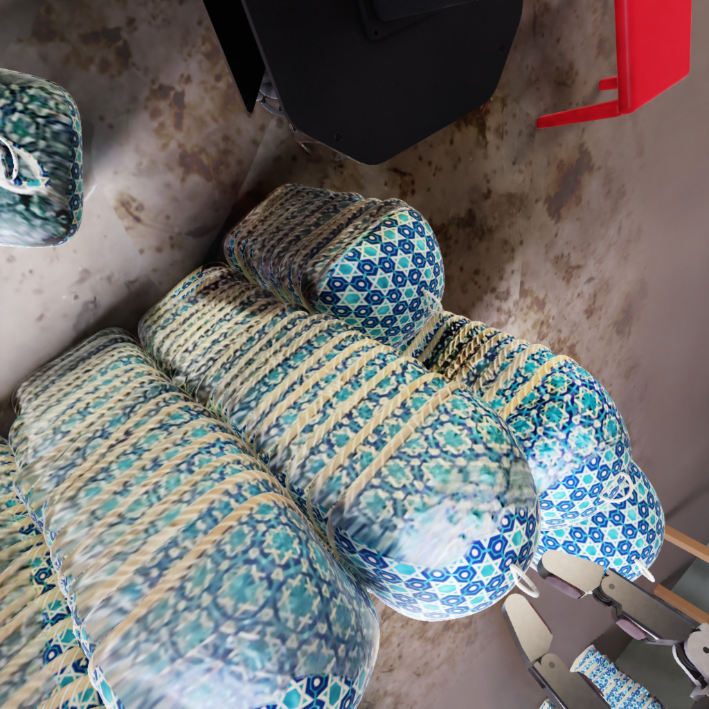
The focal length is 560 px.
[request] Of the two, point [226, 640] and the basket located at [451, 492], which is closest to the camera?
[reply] point [226, 640]
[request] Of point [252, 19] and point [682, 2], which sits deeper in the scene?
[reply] point [682, 2]
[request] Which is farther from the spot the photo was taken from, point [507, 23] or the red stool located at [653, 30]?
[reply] the red stool located at [653, 30]
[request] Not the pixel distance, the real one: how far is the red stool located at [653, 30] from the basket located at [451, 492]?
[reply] 123.6 cm
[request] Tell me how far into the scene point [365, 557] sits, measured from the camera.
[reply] 52.7 cm
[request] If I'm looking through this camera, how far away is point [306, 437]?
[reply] 61.2 cm
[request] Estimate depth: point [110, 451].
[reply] 64.5 cm
